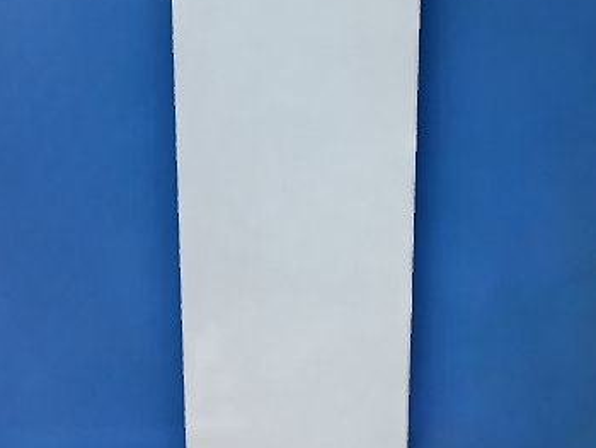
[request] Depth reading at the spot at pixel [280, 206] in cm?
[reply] About 13 cm.
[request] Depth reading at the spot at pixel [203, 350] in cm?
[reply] About 13 cm.
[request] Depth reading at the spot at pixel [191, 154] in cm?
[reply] About 12 cm.
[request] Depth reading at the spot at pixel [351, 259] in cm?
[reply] About 13 cm.
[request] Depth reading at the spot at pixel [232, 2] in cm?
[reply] About 12 cm.
